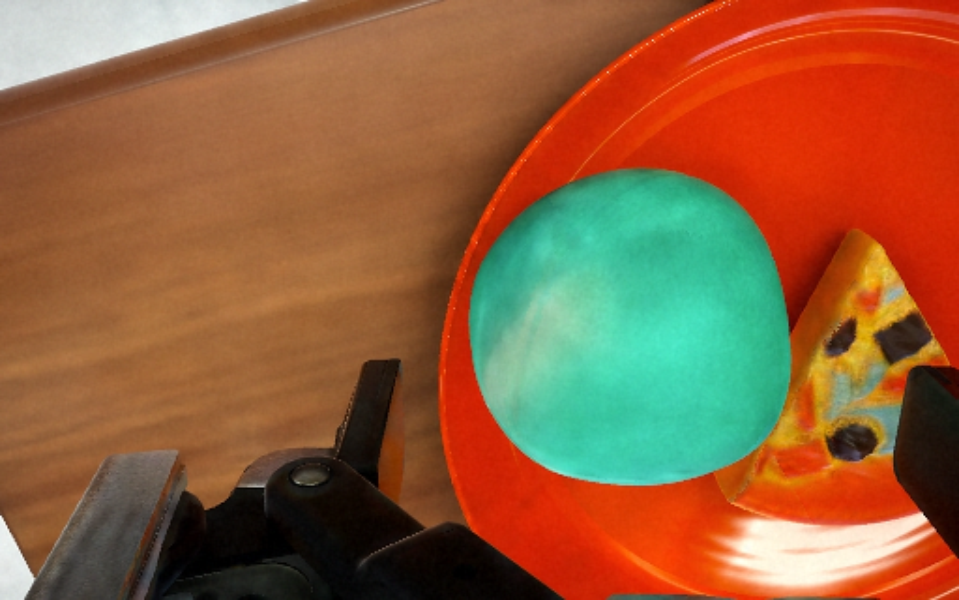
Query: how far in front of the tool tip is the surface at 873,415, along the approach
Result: 32 millimetres ahead.
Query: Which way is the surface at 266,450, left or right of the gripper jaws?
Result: The surface at 266,450? left.
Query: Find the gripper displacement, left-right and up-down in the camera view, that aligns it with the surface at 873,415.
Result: Move 59 millimetres right and 23 millimetres down.
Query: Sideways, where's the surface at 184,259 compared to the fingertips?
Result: 101 millimetres left, roughly.
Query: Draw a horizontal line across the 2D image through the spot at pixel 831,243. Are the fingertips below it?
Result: Yes.
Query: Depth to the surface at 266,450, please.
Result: Its depth is about 237 millimetres.
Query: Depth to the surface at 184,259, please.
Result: Its depth is about 219 millimetres.
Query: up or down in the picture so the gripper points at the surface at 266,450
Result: Should be down.
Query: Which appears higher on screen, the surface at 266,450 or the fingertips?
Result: In the picture, the fingertips appear higher than the surface at 266,450.
